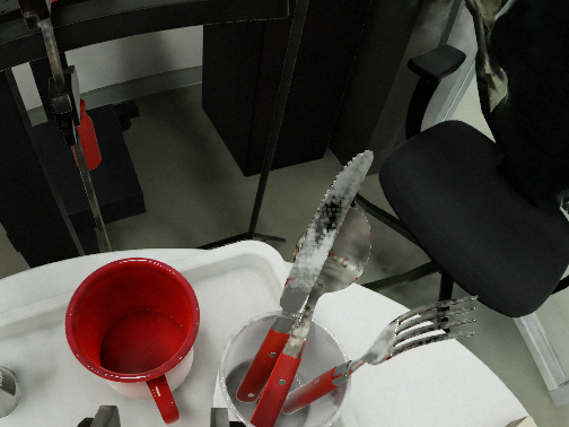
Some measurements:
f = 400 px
The image puts the red mug located at <148, 353> at a depth of 30.0 cm.
Relative to the camera, the knife located at <313, 261> sits at a depth of 21.9 cm.
The segment joining the knife located at <313, 261> and the red mug located at <148, 353> has a length of 17.3 cm.
The fork located at <384, 341> lies at roughly 19.0 cm from the camera.
